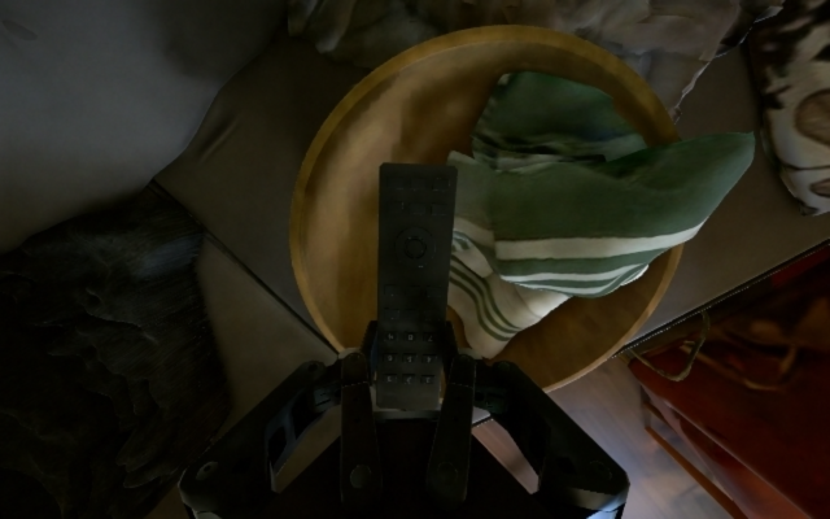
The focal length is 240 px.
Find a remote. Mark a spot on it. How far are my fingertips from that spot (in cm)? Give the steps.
Where the fingertips would meet: at (410, 332), depth: about 17.3 cm
Remote: at (407, 360), depth: about 15.7 cm
Forward = object depth - fingertip depth = 15.7 - 17.3 = -1.6 cm
Right of the fingertips: about -0.2 cm
Down from the fingertips: about 1.3 cm
Straight-line distance = sqrt(forward^2 + right^2 + down^2) = sqrt((-1.6)^2 + (-0.2)^2 + 1.3^2) = 2.1 cm
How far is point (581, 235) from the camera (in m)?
0.148
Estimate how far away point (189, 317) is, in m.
0.322
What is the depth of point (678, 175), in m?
0.123
